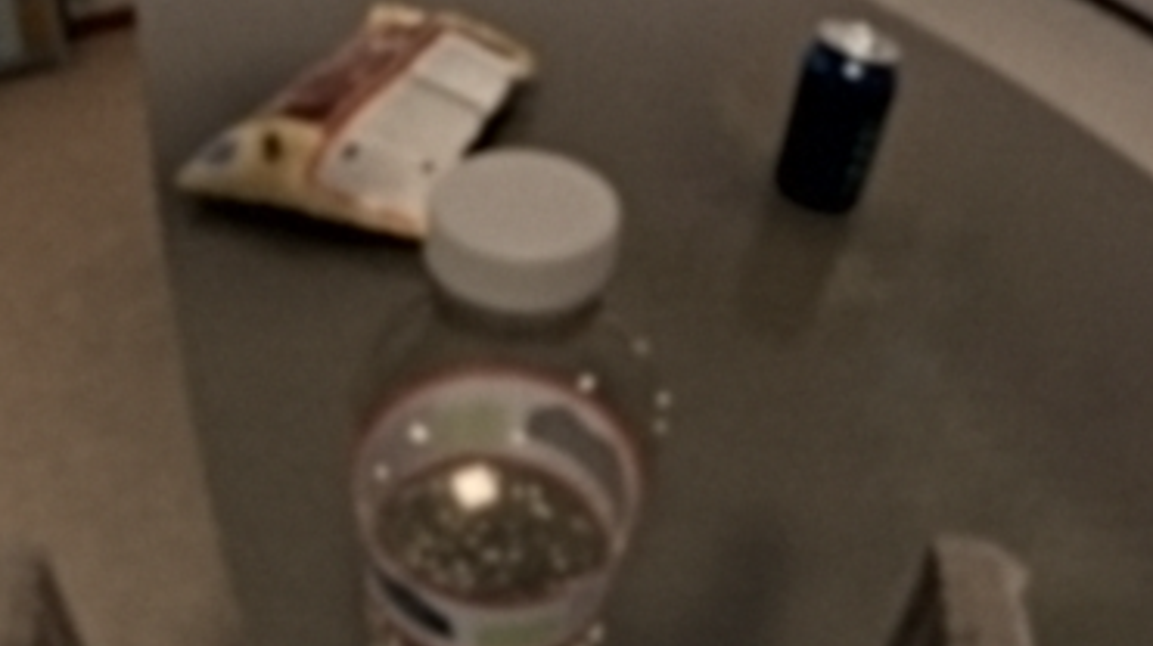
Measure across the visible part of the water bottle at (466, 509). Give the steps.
Real size ≈ 5.3 cm
Opposite edges: (351, 498), (636, 527)
Size in pixels = √((636 - 351)² + (527 - 498)²) = 286 px
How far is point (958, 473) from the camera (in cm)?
31.9
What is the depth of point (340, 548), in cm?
28.9
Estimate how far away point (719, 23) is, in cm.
78.0
